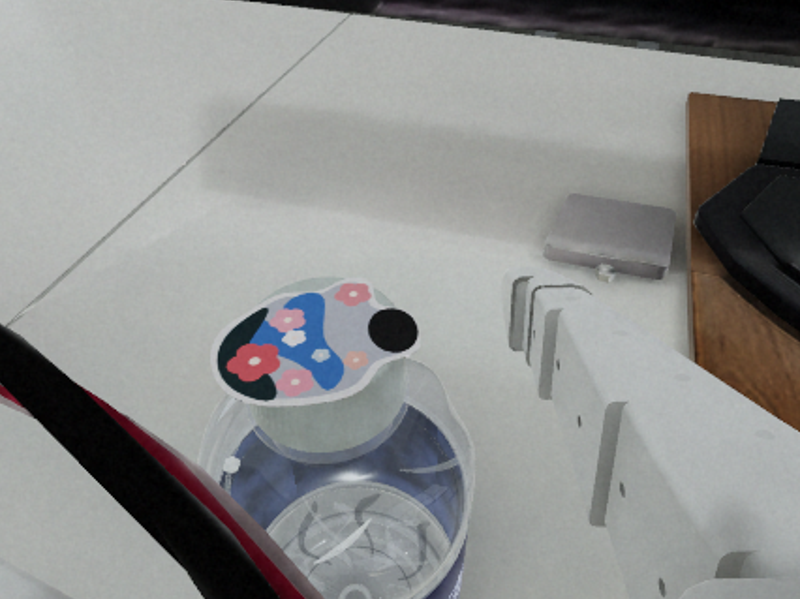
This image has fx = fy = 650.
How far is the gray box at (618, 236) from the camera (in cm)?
29.8
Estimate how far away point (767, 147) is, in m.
0.351
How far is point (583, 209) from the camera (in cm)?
32.9
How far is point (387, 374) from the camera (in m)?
0.108
